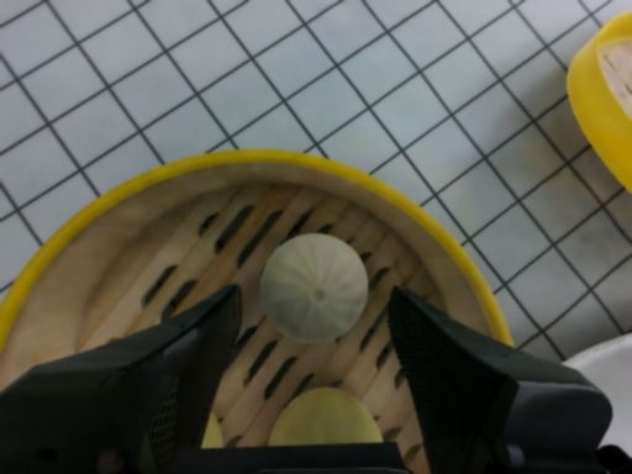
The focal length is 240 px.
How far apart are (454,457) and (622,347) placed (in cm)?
19.4

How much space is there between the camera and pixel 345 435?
0.10m

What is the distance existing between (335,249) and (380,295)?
0.05 meters

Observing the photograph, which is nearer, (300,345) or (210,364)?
(210,364)

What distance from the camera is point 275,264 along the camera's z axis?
0.339 ft

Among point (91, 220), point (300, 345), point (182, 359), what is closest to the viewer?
point (182, 359)

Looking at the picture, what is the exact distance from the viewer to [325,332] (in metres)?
0.10

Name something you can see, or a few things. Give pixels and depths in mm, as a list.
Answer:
- steamed bun (293,296): 96 mm

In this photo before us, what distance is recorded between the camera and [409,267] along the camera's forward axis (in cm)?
13.8

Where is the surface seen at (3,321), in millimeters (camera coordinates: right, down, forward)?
(-120, 32, 90)

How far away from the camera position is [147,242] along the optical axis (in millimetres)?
132

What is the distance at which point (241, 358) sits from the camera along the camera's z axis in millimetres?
130

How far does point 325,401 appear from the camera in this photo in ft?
0.35

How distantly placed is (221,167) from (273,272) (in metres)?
0.05

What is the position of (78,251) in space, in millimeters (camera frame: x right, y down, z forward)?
(-105, 6, 105)

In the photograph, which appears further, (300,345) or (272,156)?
(300,345)

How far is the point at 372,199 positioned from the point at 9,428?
0.398ft

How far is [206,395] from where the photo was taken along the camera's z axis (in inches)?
3.07
